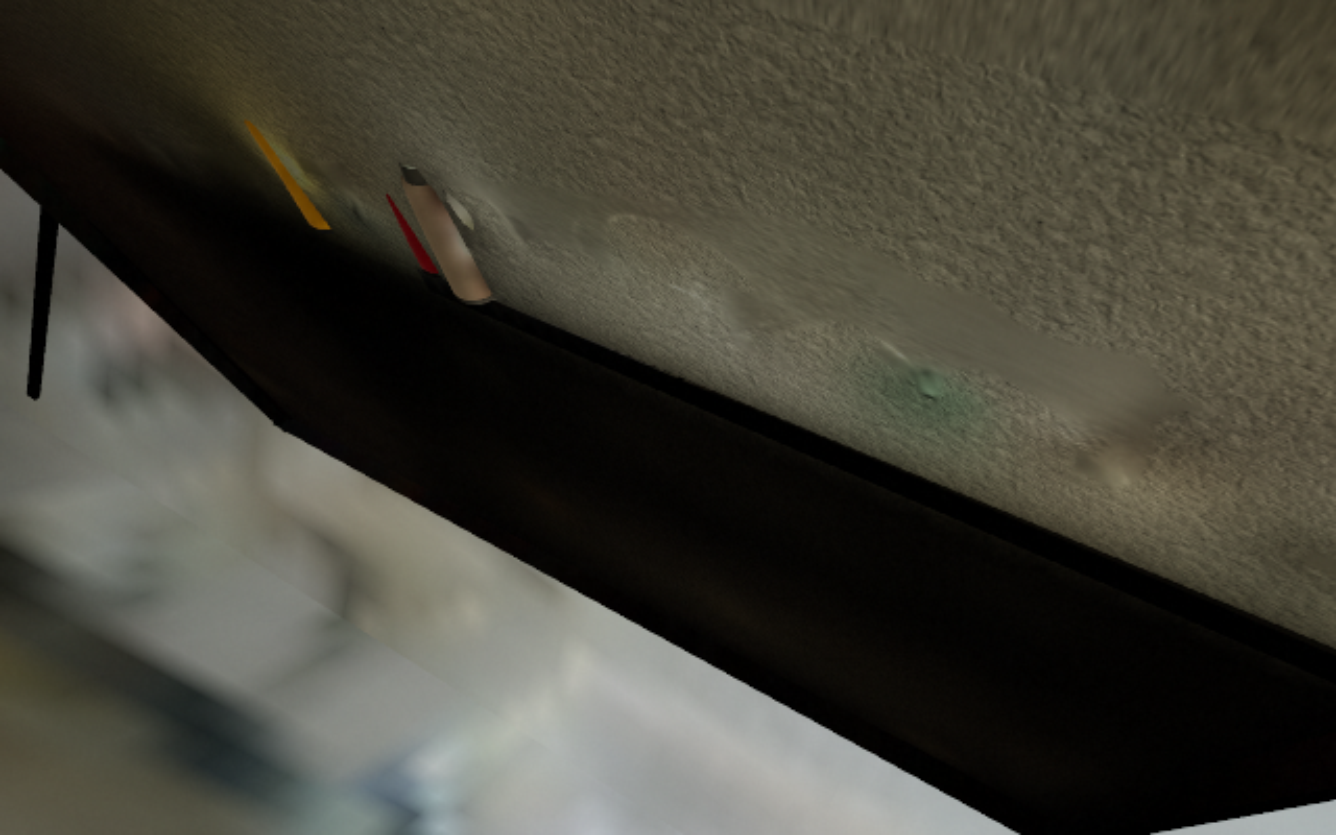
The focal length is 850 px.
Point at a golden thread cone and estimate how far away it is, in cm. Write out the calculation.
Position in the image: (307, 203)
Endpoints: (244, 122), (325, 233)
Apparent span = √((325 − 244)² + (233 − 122)²) = 137 px
Physical span ≈ 10.9 cm
Distance = focal length × physical span ÷ apparent span = 850 × 10.9 ÷ 137 = 67.6 cm
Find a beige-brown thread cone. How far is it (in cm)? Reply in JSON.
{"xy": [424, 207], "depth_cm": 56.2}
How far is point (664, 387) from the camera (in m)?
0.615
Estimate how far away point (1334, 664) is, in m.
0.459
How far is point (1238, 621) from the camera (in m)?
0.473
